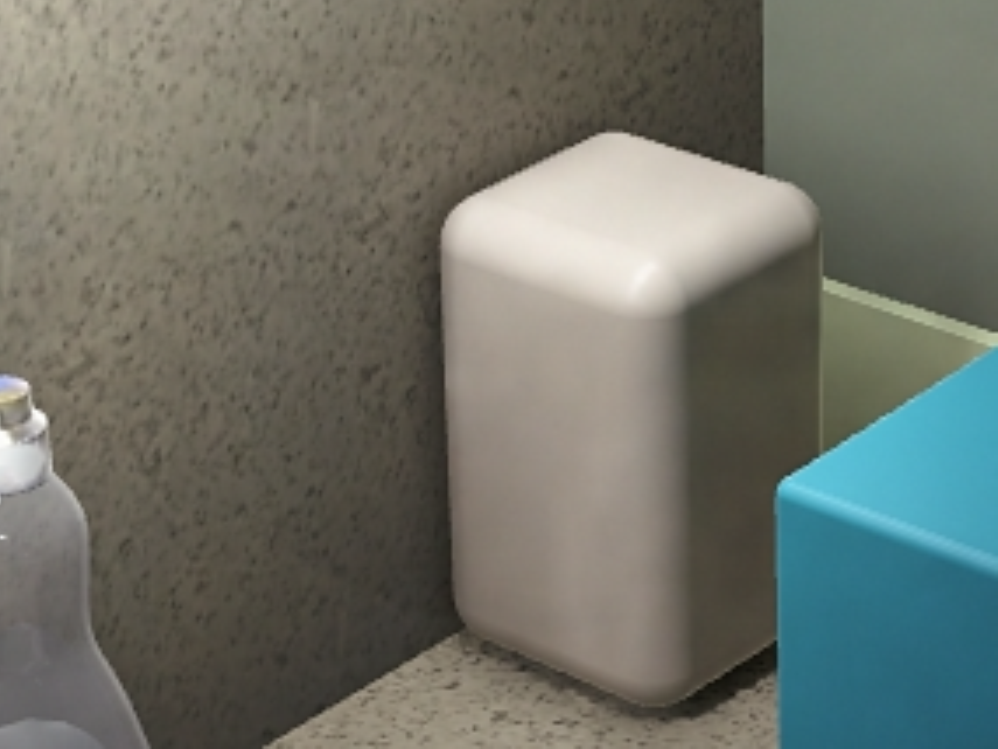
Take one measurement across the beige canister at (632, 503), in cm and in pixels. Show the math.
Real size ≈ 24.3 cm
Opposite edges: (632, 137), (632, 703)
Size in the image = 703 - 137 = 566 px
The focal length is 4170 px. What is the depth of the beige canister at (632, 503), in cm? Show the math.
Depth = focal length * real size / size in the image = 4170 * 24.3 / 566 = 179.0 cm
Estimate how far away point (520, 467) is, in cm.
178.6
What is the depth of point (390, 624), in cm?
183.3
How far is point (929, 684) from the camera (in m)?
1.462
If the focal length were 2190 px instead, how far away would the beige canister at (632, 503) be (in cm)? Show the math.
Depth = focal length * real size / size in the image = 2190 * 24.3 / 566 = 94.0 cm
